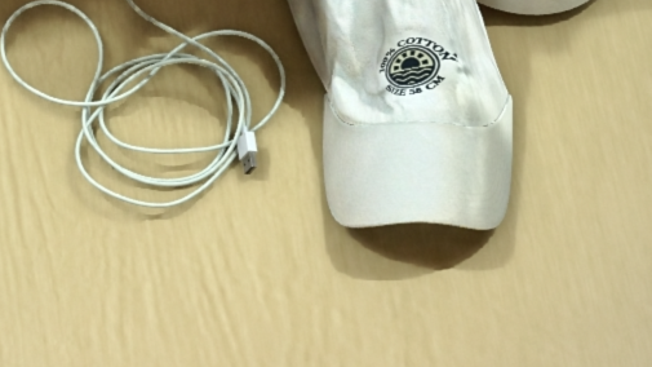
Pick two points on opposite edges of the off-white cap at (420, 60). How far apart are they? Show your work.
Real size ≈ 12.0 cm
Edge pixels: (322, 83), (490, 44)
Size in pixels = sqrt((490 - 322)^2 + (83 - 44)^2) = 172 px
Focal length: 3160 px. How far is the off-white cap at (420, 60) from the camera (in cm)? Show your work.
Distance from the camera = focal length * real size / size in pixels = 3160 * 12.0 / 172 = 220.5 cm
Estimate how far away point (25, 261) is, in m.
2.153
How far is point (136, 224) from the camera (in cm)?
216.8
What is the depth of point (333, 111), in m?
2.194
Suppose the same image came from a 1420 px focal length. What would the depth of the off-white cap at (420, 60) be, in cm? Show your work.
Distance from the camera = focal length * real size / size in pixels = 1420 * 12.0 / 172 = 99.1 cm
